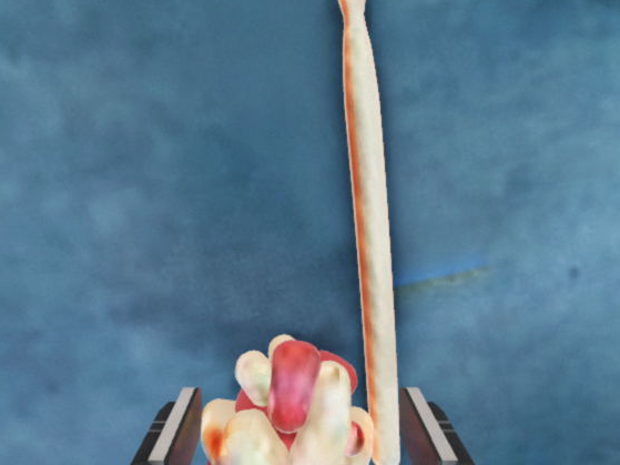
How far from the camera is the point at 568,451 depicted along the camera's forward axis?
8.05 inches

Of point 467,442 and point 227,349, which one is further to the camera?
point 467,442

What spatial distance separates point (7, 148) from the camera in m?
0.15

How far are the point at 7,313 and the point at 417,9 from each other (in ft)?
0.82

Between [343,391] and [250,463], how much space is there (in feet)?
0.13

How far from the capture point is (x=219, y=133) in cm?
15.5

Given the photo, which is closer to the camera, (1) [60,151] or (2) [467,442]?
(1) [60,151]

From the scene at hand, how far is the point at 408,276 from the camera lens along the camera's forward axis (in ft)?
0.58

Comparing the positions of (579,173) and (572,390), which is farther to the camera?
(572,390)

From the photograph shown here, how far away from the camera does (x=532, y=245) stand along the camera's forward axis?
0.18 meters

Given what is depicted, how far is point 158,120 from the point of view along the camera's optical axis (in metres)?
0.15

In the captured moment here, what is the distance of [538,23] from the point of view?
15.4cm

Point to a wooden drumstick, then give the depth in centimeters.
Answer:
(383, 365), 16.9 centimeters

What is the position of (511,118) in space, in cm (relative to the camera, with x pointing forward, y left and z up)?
(16.3, -9.8, 5.7)

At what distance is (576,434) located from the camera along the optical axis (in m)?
0.20

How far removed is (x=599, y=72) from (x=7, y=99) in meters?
0.28

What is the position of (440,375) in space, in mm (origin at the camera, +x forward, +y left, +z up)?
(190, -68, -74)

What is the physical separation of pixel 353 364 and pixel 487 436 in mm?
85
